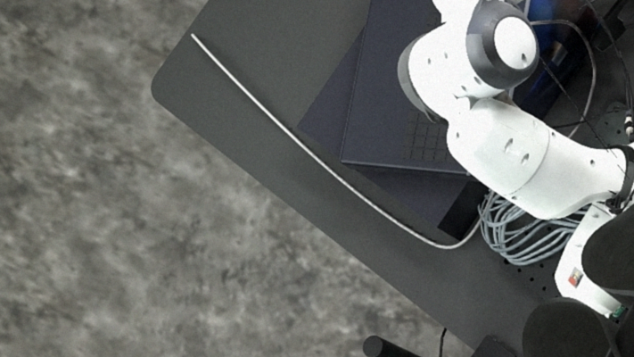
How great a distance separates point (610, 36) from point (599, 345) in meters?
1.250

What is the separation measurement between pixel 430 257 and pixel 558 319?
5.788 ft

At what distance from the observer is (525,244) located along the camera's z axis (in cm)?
440.4

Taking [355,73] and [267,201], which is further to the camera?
[267,201]

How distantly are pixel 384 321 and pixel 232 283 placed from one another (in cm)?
34.8

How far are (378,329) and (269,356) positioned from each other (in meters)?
0.235

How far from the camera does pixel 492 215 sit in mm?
4457

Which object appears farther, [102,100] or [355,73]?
[102,100]

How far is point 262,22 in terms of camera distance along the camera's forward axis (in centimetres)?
471.5

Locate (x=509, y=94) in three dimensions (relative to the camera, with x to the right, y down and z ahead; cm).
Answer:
(27.1, -11.8, 412.4)

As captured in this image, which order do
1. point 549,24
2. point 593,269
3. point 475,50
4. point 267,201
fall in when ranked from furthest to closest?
point 267,201, point 549,24, point 475,50, point 593,269

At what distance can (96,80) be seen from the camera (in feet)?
19.778

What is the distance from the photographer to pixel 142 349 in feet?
19.102

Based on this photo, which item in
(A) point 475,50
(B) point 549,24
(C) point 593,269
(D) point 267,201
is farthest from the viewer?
(D) point 267,201

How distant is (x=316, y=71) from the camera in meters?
4.651

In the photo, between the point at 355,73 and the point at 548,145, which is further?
the point at 355,73

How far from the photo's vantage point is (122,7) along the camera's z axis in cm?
604.4

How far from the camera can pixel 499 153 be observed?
12.410 feet

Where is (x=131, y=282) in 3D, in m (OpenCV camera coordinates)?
(-0.371, 0.208, 5.871)

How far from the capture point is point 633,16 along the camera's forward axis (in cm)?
398.6

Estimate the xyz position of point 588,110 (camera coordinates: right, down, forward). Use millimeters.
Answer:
(411, -103, 4431)

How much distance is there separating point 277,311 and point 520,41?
203.4cm

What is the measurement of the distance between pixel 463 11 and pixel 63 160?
232.7cm
